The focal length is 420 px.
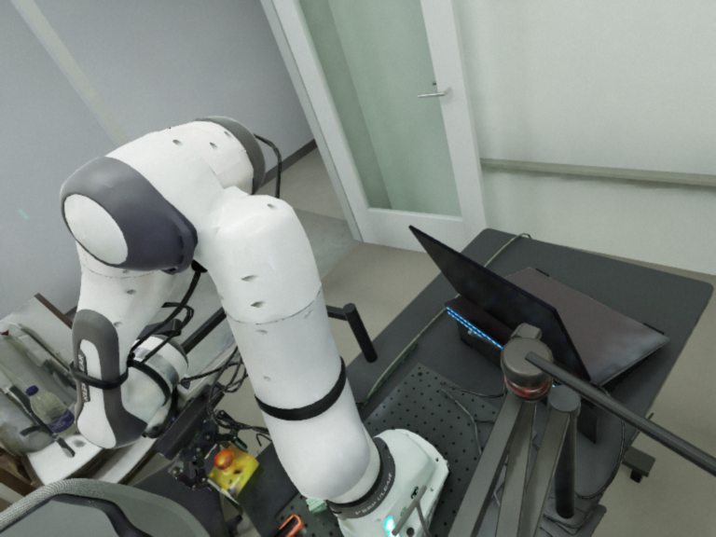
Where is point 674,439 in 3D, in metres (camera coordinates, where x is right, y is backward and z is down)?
(0.237, -0.316, 0.128)

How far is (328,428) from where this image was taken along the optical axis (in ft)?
1.56

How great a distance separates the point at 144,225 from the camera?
35.2 centimetres

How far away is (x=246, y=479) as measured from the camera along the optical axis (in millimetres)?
822

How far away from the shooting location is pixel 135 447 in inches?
64.19

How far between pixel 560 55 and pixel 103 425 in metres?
1.98

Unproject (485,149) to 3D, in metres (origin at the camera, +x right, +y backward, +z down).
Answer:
(0.680, -2.264, -0.635)

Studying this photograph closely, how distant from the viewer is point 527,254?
1220 millimetres

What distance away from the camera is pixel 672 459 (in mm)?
1421

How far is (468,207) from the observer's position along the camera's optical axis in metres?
2.22

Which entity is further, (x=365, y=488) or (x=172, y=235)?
(x=365, y=488)

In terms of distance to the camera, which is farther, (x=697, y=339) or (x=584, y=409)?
(x=697, y=339)

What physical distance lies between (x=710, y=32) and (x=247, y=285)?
179.4 cm

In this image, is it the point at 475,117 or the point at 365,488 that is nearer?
the point at 365,488

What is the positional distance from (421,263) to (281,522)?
1925 millimetres

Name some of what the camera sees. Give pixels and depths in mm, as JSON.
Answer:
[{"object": "water bottle", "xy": [48, 404], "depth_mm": 1506}, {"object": "stop button", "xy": [233, 468], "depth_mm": 815}]

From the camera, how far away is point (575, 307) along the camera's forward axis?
3.094ft

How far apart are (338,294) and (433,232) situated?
69.1cm
